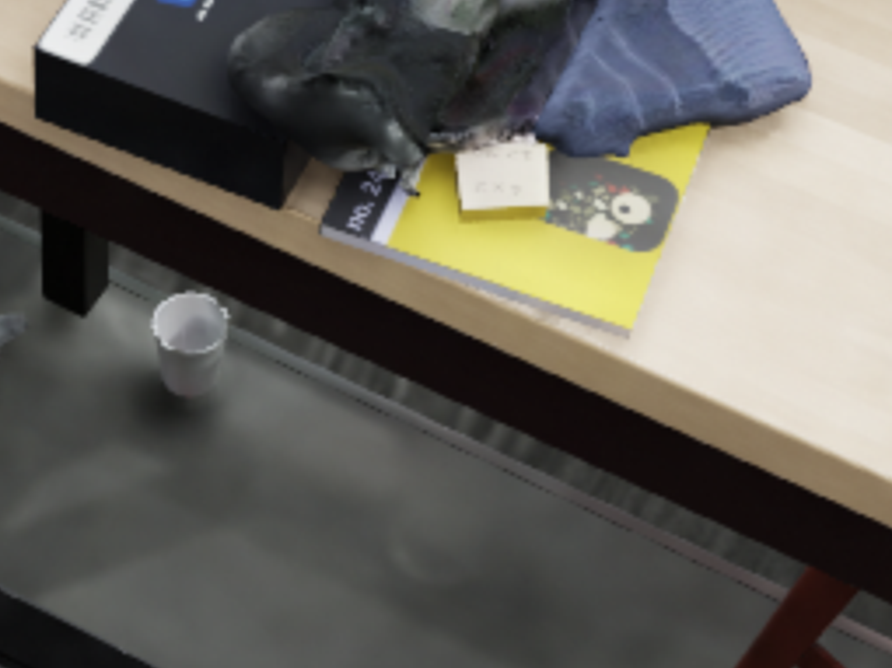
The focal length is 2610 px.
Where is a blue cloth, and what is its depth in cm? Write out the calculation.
Pixel: (687, 1)
Edges: (594, 7), (796, 101)
Span in the image = sqrt((796 - 594)^2 + (101 - 7)^2) = 223 px
Actual span ≈ 11.7 cm
Distance = focal length * actual span / span in the image = 2610 * 11.7 / 223 = 136.9 cm
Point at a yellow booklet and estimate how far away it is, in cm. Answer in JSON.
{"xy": [582, 264], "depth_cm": 130.7}
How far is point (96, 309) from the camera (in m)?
2.566
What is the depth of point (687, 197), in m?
1.350
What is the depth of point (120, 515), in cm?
241.4
